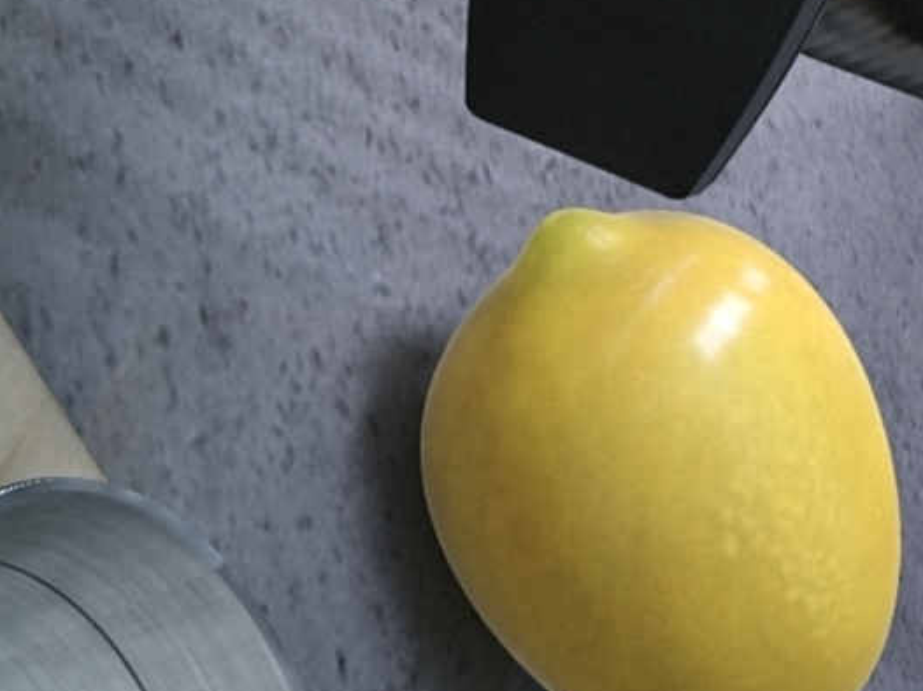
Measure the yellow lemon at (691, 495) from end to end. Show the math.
Physical size: about 7.8 cm
Edge pixels: (467, 315), (882, 649)
Size in pixels = sqrt((882 - 467)^2 + (649 - 315)^2) = 533 px
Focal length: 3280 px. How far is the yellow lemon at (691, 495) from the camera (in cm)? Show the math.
Depth = focal length * physical size / size in pixels = 3280 * 7.8 / 533 = 48.0 cm
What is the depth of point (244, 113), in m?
0.453
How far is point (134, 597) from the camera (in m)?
0.187
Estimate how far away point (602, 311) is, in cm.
44.8
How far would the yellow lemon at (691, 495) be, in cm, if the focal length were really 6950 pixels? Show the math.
Depth = focal length * physical size / size in pixels = 6950 * 7.8 / 533 = 101.7 cm
